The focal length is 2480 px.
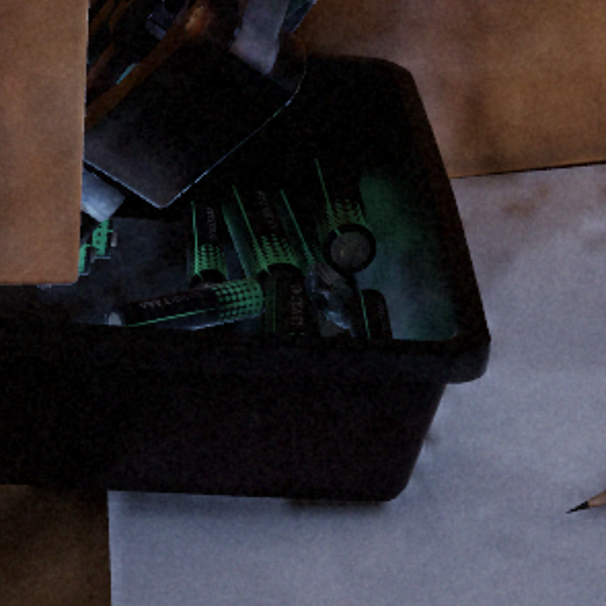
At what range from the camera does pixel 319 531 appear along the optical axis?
58.4cm

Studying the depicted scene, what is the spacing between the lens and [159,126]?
1.808 feet

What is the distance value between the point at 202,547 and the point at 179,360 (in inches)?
2.05

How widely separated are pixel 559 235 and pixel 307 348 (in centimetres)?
17.1

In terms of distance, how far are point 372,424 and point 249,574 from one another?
0.045 meters

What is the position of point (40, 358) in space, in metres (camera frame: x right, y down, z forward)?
(-0.058, 0.012, 0.549)

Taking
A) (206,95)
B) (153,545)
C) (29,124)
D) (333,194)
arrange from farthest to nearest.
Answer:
1. (333,194)
2. (153,545)
3. (206,95)
4. (29,124)

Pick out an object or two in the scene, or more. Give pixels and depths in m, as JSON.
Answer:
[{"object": "battery", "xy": [270, 237], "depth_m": 0.675}]

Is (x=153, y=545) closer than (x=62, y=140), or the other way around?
(x=62, y=140)

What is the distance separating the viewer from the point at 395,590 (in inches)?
22.08

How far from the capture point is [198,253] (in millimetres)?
671

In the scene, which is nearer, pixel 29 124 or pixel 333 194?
pixel 29 124

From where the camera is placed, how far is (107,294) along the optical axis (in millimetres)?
664

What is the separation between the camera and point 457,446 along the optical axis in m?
0.612

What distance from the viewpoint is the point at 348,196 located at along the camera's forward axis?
0.675m

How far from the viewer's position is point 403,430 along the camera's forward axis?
57.8 cm

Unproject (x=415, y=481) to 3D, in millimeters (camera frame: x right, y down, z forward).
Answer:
(27, 43, 600)
